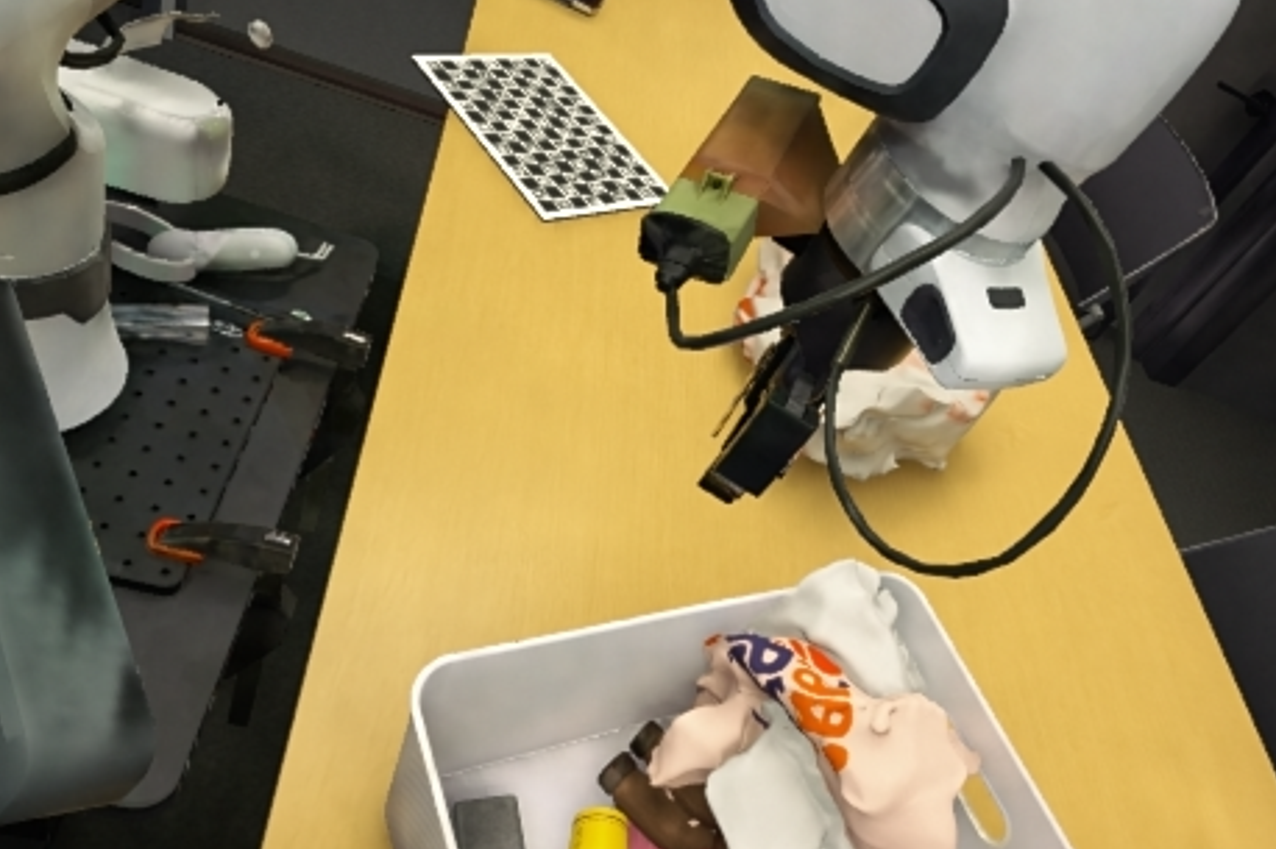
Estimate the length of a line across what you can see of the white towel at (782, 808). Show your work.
True size ≈ 7.4 cm
Opposite edges: (724, 833), (826, 790)
Size in the image = sqrt((826 - 724)^2 + (833 - 790)^2) = 111 px
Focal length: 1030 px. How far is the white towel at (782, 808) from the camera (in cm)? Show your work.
Distance from the camera = focal length * true size / size in the image = 1030 * 7.4 / 111 = 68.7 cm
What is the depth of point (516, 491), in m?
0.88
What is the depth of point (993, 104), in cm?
37.3
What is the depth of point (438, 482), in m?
0.86
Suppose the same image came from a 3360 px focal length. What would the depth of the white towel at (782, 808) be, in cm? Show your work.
Distance from the camera = focal length * true size / size in the image = 3360 * 7.4 / 111 = 224.0 cm
